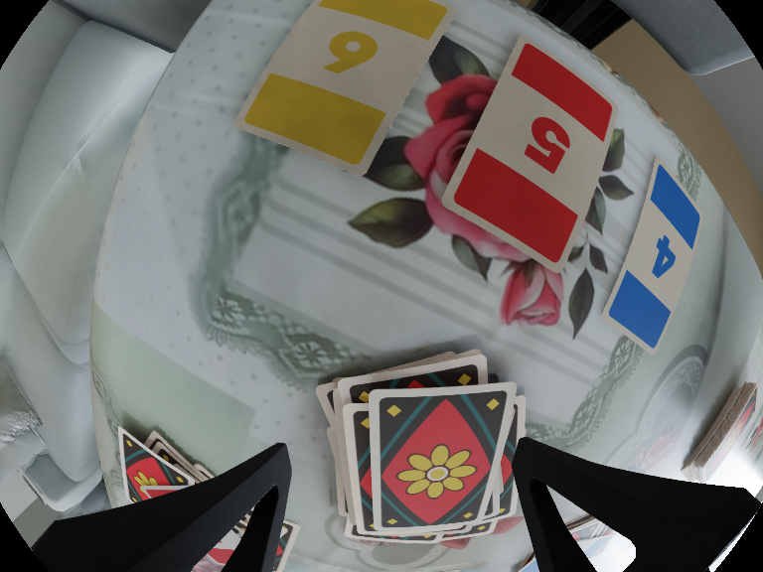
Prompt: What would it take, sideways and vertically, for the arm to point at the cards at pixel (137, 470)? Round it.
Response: Left 0.15 meters; down 0.06 meters.

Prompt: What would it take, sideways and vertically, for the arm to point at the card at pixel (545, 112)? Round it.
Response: Right 0.05 meters; up 0.12 meters.

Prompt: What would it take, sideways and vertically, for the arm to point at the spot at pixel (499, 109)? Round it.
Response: Right 0.03 meters; up 0.12 meters.

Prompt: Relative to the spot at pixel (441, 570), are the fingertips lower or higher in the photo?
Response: Higher.

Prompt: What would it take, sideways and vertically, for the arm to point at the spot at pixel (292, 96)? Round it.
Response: Left 0.04 meters; up 0.12 meters.

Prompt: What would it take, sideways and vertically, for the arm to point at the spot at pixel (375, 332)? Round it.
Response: Left 0.01 meters; up 0.04 meters.

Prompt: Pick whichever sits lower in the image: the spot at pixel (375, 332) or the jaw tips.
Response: The jaw tips.

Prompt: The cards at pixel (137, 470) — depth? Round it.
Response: ~0.11 meters.

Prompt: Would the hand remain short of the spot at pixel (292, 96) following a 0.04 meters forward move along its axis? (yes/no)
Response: No.

